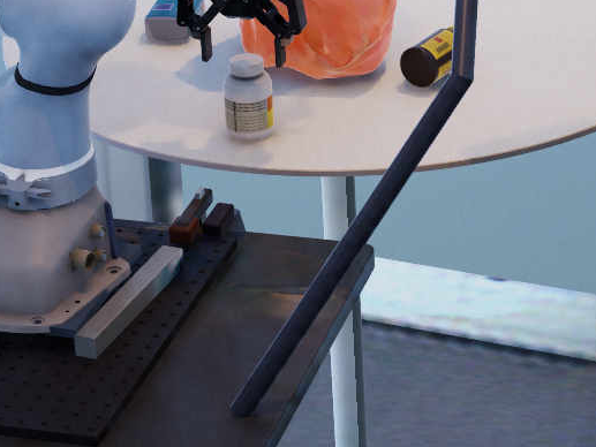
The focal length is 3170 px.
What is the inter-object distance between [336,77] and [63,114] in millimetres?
595

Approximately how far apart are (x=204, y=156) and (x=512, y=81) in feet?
1.344

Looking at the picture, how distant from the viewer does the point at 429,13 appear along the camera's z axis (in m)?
4.061

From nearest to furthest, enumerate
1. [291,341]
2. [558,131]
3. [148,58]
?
[291,341] → [558,131] → [148,58]

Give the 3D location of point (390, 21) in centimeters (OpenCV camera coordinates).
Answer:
(11.3, -24.7, 387.1)

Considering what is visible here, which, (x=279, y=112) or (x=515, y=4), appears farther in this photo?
(x=515, y=4)

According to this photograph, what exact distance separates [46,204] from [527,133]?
634 mm

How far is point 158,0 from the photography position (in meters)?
4.055

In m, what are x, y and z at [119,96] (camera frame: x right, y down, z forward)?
(-0.219, -0.156, 3.876)

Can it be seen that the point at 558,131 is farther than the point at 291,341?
Yes

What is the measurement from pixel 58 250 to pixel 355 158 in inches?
17.60

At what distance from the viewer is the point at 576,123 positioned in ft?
12.286

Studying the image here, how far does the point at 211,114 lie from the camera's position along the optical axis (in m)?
3.815

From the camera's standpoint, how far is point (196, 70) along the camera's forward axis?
154.84 inches

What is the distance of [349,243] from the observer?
320.8 centimetres

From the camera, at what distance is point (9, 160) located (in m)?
3.410

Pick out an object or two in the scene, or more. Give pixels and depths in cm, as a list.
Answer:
- black bottle (424, 61): 382.8 cm
- short wide supplement bottle (250, 119): 372.9 cm

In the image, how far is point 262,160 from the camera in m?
3.695
